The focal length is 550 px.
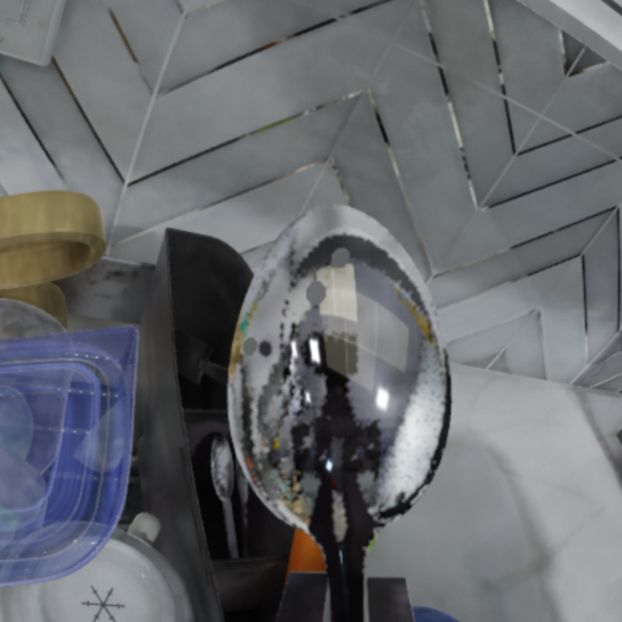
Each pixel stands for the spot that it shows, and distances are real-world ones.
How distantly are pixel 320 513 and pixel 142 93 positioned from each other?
368mm

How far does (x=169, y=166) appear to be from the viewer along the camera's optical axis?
419mm

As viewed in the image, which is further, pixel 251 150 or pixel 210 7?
pixel 251 150

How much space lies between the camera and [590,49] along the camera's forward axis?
1.224 ft

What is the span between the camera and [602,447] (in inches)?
24.65

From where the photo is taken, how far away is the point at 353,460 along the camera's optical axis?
84 millimetres

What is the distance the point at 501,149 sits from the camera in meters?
0.434

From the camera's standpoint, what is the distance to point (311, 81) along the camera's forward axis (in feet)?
1.250

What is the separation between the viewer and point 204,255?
1.098 feet

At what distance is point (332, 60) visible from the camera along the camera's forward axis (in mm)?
371

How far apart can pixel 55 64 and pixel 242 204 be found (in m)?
0.191

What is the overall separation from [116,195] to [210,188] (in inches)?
3.17

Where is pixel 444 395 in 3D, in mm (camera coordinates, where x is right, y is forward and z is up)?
(22, 89, -14)

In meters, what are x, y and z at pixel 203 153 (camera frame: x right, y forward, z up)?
(-0.086, 0.414, 0.121)

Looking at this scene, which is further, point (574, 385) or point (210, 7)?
point (574, 385)

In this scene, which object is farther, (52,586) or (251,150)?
(251,150)

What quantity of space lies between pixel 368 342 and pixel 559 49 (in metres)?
0.404
